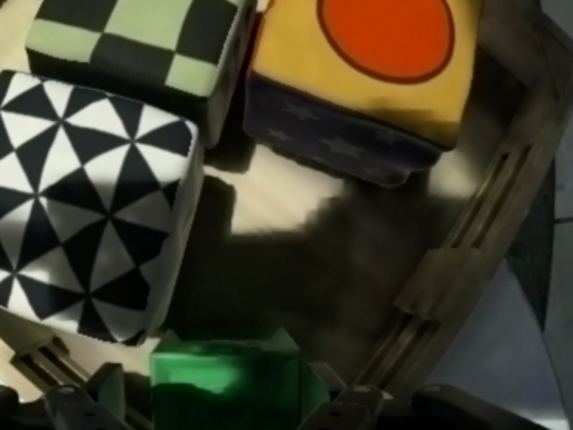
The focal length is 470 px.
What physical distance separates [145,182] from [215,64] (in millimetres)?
43

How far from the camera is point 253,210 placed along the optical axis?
8.54 inches

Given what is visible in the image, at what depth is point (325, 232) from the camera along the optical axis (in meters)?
0.220

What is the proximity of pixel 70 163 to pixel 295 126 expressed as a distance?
87 millimetres

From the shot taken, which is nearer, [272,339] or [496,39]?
[272,339]

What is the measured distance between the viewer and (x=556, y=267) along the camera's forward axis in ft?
3.308

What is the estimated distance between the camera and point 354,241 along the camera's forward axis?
0.222 m

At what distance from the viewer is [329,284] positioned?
0.718 feet

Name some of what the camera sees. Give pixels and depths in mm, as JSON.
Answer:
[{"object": "yellow picture cube", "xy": [402, 42], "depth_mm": 150}]

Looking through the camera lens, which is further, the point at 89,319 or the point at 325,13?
the point at 325,13

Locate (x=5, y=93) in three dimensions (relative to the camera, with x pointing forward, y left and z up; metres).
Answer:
(0.133, 0.093, 0.040)

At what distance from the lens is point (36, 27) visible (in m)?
0.133

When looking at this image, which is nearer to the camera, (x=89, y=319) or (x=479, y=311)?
(x=89, y=319)

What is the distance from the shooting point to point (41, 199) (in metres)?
0.130

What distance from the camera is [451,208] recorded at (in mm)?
230

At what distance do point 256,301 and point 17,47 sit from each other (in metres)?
0.182

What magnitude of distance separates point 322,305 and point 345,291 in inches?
0.51

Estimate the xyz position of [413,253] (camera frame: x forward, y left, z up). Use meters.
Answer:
(0.225, -0.063, -0.019)
